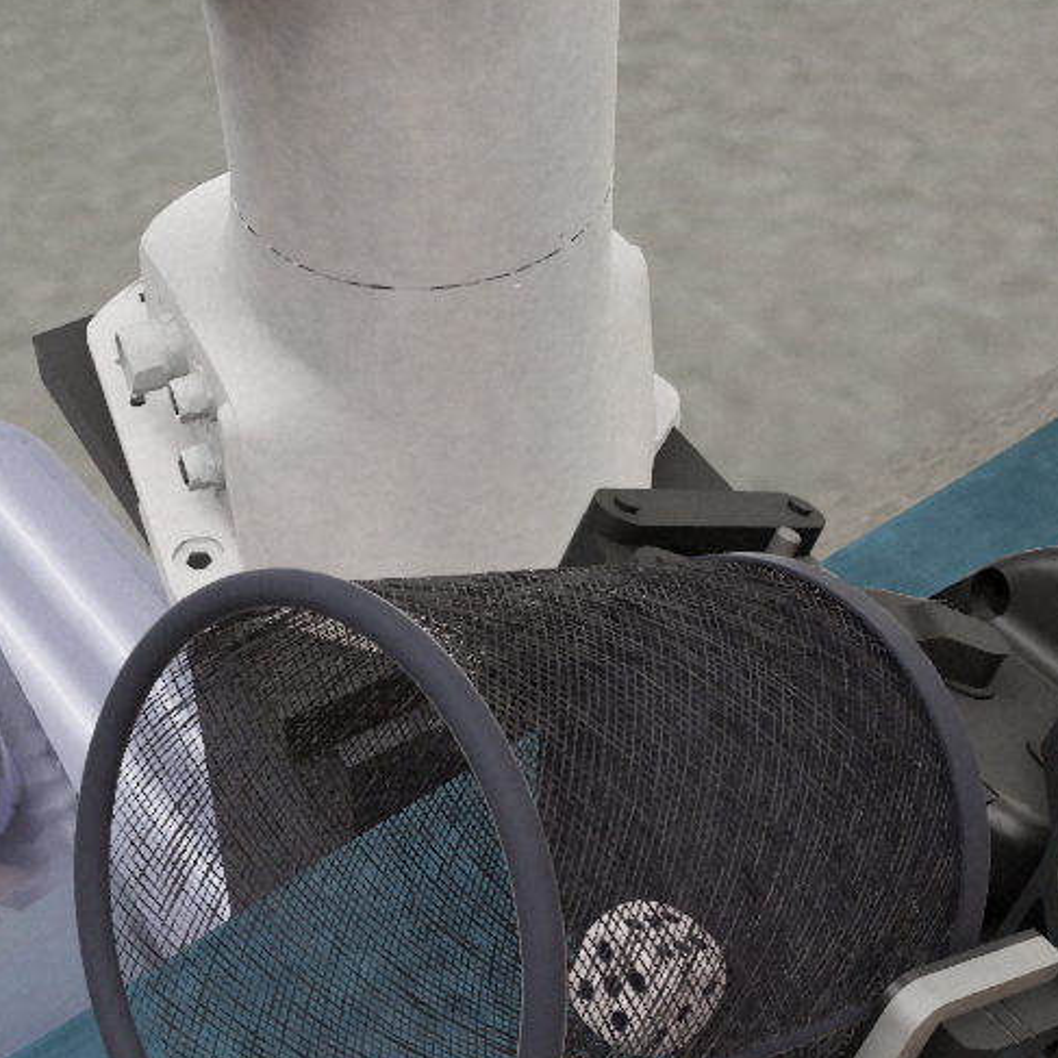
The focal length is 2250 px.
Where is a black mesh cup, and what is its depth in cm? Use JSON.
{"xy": [854, 822], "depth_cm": 30.1}
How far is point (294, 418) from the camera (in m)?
0.65
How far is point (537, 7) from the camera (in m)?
0.56
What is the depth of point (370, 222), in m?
0.59
